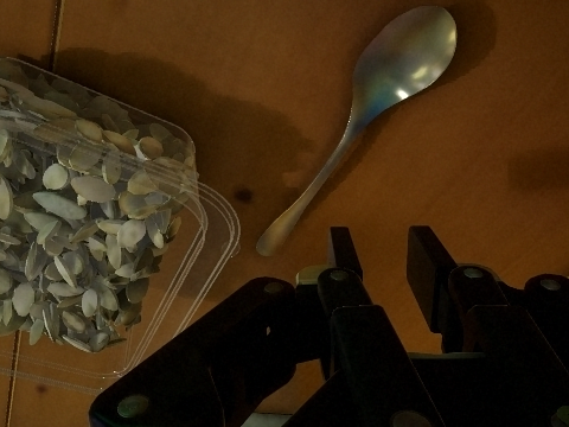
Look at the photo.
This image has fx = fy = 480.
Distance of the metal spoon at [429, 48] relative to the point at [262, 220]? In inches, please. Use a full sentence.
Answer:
Going straight from the point at [262, 220] to the metal spoon at [429, 48] covers 5.1 in.
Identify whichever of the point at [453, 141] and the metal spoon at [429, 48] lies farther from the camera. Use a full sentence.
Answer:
Between the point at [453, 141] and the metal spoon at [429, 48], the one lying at greater depth is the point at [453, 141].
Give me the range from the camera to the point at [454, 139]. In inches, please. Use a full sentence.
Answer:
The point at [454, 139] has a depth from the camera of 9.0 in.
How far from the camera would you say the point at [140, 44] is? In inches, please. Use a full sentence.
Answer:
The z-distance from the camera to the point at [140, 44] is 8.0 in.
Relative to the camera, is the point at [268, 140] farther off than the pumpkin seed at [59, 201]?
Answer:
yes
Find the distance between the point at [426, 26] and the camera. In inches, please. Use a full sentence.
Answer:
From where the picture was taken, the point at [426, 26] is about 7.1 in away.
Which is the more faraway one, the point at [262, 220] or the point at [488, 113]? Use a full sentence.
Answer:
Of the point at [262, 220] and the point at [488, 113], the one farther from the camera is the point at [262, 220].
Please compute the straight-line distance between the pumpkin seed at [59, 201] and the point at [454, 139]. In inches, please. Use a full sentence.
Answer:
Taking depth into account, the pumpkin seed at [59, 201] and the point at [454, 139] are 7.1 in apart.
